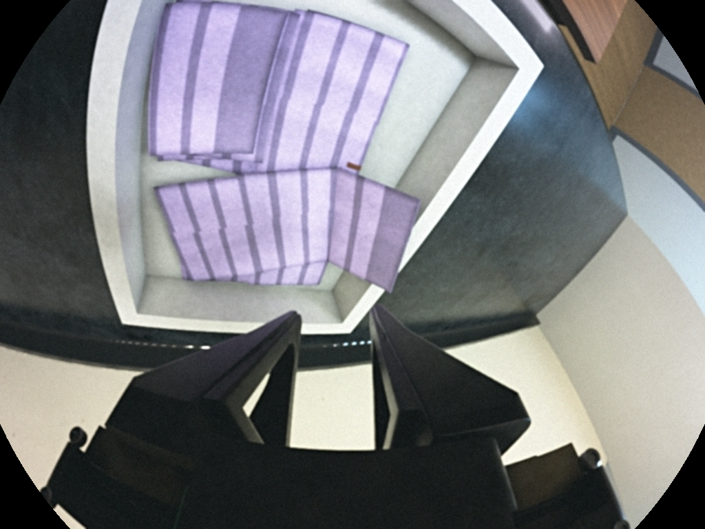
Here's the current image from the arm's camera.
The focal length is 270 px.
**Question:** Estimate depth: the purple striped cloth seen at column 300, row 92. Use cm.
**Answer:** 16.0 centimetres

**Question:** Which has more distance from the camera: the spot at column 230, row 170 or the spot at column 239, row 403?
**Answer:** the spot at column 230, row 170

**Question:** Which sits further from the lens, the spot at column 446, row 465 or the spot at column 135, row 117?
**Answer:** the spot at column 135, row 117

